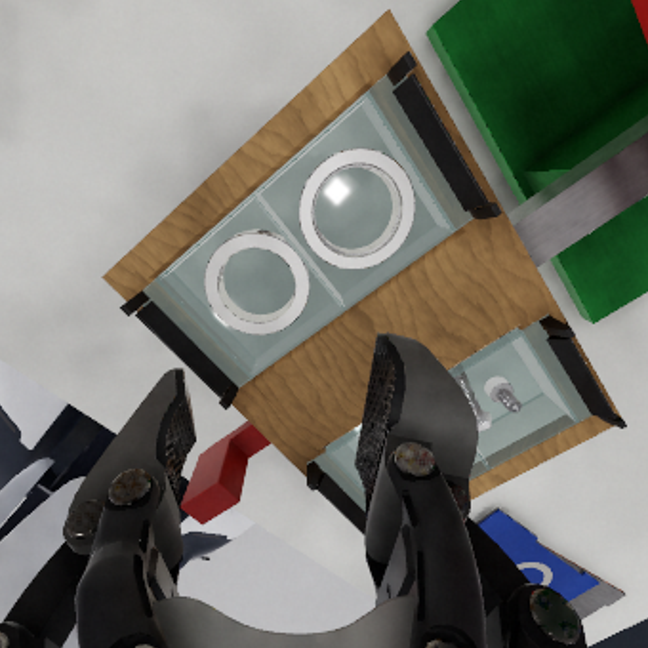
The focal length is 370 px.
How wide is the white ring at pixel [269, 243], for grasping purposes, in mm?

47 millimeters

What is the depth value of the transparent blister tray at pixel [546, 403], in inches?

8.1 inches

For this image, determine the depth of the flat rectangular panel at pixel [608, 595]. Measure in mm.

349 millimeters

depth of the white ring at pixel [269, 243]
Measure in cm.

16.1 centimeters

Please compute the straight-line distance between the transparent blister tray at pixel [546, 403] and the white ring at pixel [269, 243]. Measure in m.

0.177 meters

